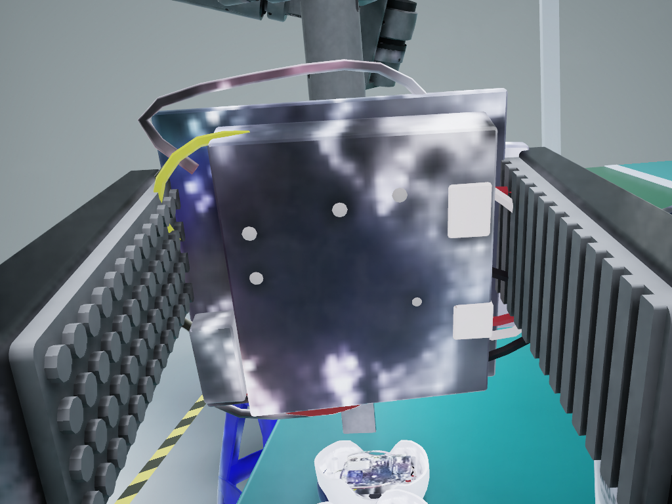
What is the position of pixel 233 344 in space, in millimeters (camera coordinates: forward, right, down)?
(106, -16, 14)

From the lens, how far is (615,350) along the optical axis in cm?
6.2

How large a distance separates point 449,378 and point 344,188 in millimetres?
36

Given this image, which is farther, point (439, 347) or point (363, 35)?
point (363, 35)

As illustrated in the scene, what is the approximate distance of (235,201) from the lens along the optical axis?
0.094 meters

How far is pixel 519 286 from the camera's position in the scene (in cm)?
9.5

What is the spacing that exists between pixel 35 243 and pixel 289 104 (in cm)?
4.1

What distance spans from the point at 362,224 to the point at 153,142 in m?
0.033

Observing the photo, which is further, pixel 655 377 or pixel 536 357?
pixel 536 357

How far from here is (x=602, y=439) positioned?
6.9 cm

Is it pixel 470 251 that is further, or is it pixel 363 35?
pixel 363 35

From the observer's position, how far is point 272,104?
0.323 feet

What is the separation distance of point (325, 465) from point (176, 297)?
47.7 cm

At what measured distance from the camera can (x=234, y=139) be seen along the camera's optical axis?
9.3 centimetres

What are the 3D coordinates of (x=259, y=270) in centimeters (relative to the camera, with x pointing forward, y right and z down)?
(9.8, -1.1, 0.3)

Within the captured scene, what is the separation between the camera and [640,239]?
0.065m

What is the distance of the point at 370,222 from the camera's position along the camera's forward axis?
0.095m

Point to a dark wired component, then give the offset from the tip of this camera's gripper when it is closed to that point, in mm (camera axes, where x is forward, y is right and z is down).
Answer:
[313,279], offset (-9, -4, 7)
